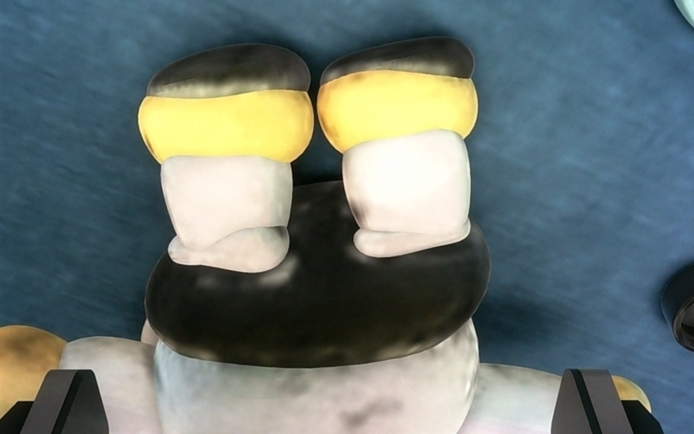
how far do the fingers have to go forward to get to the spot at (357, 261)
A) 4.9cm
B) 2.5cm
B)
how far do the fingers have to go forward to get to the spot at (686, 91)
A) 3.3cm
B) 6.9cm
B)
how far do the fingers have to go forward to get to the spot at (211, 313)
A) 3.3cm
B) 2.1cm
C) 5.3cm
B)
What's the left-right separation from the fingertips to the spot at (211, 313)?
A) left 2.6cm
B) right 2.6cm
A)
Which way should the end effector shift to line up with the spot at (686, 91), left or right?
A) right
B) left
A)
